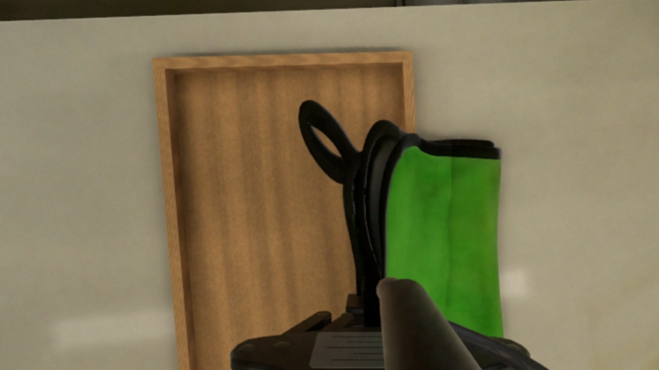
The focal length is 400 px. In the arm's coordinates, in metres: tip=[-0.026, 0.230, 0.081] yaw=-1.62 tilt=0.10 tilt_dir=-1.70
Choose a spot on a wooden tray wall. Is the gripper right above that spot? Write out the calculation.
Wooden tray wall: pixel (186, 358)
Where the gripper would land: (351, 251)
Error right in the picture ≈ -0.126 m
Error up in the picture ≈ -0.074 m
Picture right, in the arm's axes = (cos(yaw), sin(yaw)) = (cos(-1.62), sin(-1.62)) = (-0.049, -0.999)
Picture up, in the arm's axes = (-sin(yaw), cos(yaw)) = (0.999, -0.049)
Move = error right × picture right + error up × picture up = -0.126 × (-0.049, -0.999) + (-0.074) × (0.999, -0.049) = (-0.068, 0.130) m
Target = tip + move = (-0.026, 0.230) + (-0.068, 0.130) = (-0.094, 0.360) m
Length of the move = √((-0.068)² + 0.130²) = 0.147 m
Lined up (within 0.02 m)? 0.147 ≥ 0.02, so no
